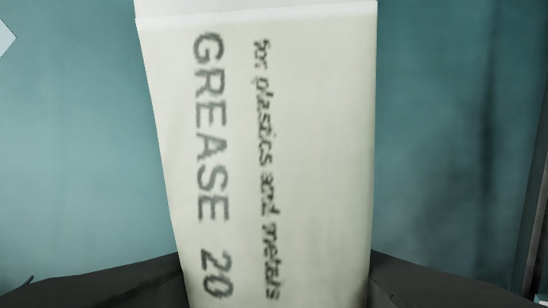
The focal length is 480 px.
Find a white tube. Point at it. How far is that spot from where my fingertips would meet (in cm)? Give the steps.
Where the fingertips would meet: pixel (281, 271), depth ≈ 7.4 cm
White tube: pixel (228, 121), depth ≈ 6.0 cm
Ahead = object depth − fingertip depth = 6.0 − 7.4 = -1.4 cm
Right of the fingertips ≈ -0.6 cm
Down from the fingertips ≈ -2.3 cm
Straight-line distance = √(ahead² + right² + down²) = √((-1.4)² + (-0.6)² + (-2.3)²) = 2.8 cm
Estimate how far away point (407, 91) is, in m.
0.100
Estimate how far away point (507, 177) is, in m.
0.106
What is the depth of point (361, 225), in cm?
6.1
